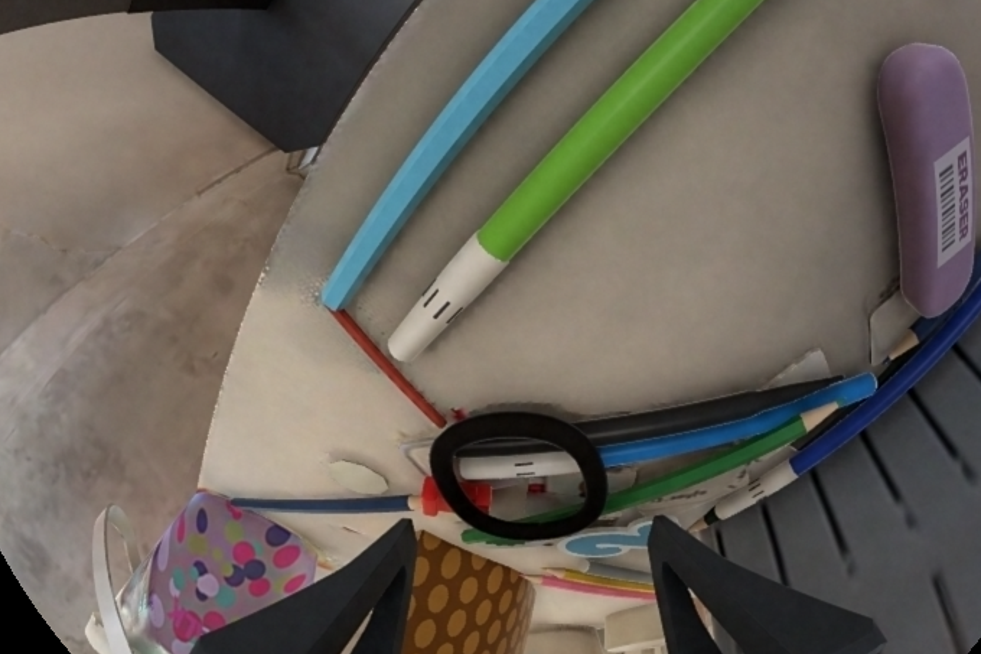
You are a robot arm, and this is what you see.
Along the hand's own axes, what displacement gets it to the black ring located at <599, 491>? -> 0.8 inches right; 0.3 inches up; 0.5 inches forward
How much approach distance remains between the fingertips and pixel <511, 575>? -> 2.8 inches
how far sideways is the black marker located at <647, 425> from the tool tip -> 1.3 inches right
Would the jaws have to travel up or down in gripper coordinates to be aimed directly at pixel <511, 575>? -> Down
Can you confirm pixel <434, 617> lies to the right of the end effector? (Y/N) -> N
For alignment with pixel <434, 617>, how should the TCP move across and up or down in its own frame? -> 1.8 inches left; 4.0 inches down
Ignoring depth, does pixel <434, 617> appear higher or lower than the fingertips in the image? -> Lower
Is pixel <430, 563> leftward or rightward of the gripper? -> Left
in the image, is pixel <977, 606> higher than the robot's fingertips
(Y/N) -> N
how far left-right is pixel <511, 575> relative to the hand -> 0.4 inches left
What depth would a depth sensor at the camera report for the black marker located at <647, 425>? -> 4.3 inches
